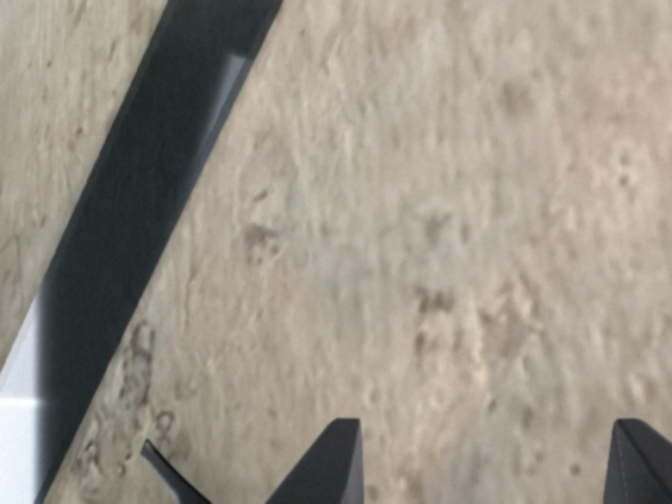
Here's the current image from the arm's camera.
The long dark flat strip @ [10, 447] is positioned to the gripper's left.
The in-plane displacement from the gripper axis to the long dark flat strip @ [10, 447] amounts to 0.18 meters left and 0.20 meters down.
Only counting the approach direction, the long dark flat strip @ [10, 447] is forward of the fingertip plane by 0.22 meters.
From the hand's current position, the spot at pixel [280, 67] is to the left.
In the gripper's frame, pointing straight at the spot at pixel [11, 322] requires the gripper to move down.
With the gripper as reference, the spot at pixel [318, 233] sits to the left.
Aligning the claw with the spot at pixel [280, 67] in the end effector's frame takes 0.06 meters left and 0.03 meters down.
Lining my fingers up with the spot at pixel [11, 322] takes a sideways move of 0.20 meters left.
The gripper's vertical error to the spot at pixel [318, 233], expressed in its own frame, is 0.07 meters down.
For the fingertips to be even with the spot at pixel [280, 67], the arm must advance 0.24 meters.
